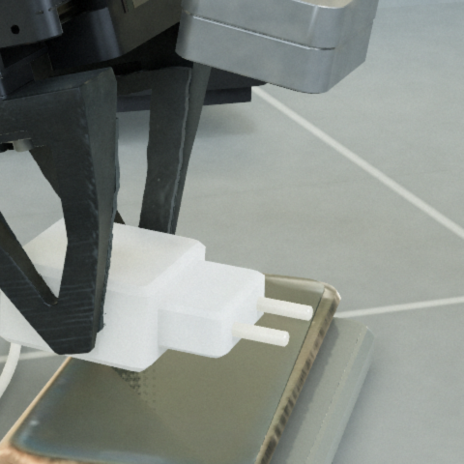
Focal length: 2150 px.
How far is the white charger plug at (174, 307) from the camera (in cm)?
57.5
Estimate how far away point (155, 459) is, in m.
0.588
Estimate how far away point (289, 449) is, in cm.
61.7
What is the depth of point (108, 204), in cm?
55.9
